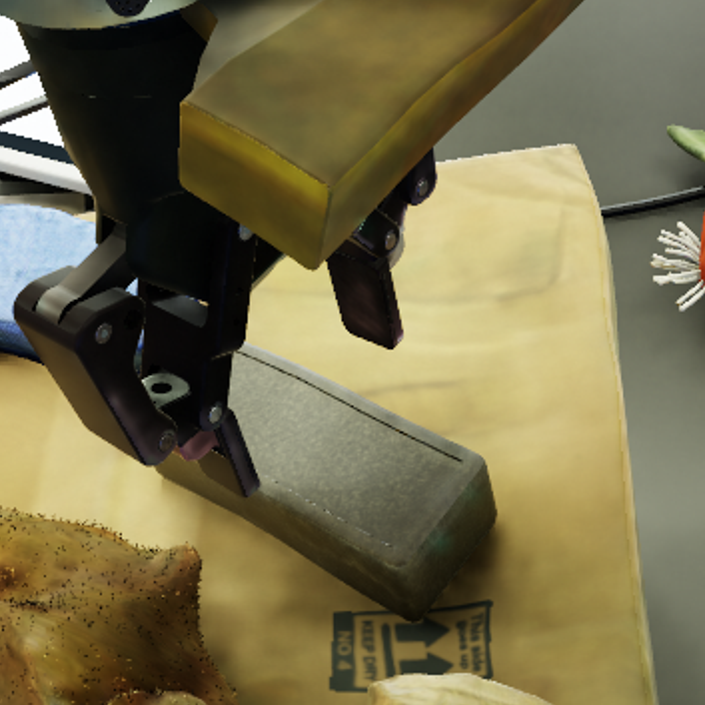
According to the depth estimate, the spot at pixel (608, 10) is 115 cm from the camera.
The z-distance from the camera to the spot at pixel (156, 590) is 46 cm.
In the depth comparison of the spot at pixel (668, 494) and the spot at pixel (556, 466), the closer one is the spot at pixel (556, 466).
